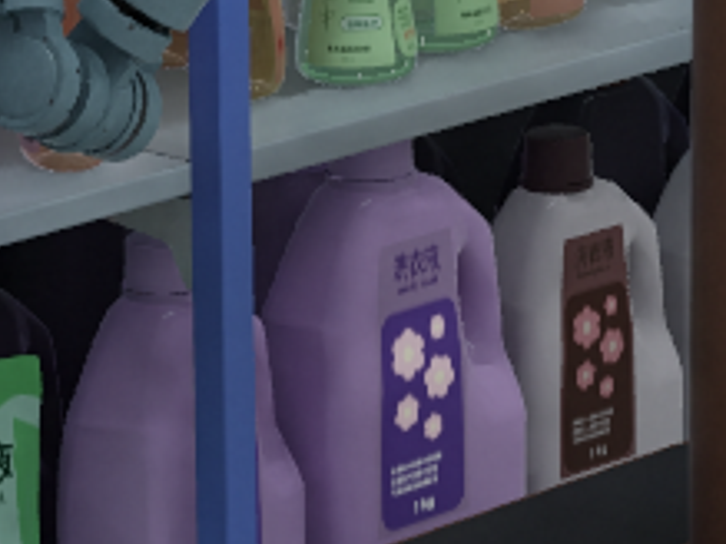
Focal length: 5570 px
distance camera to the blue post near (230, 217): 3.70 m
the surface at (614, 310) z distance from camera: 4.12 m
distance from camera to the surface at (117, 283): 4.03 m
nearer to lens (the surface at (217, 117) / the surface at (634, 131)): The surface at (217, 117)
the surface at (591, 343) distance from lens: 4.11 m
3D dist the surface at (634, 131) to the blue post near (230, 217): 0.67 m
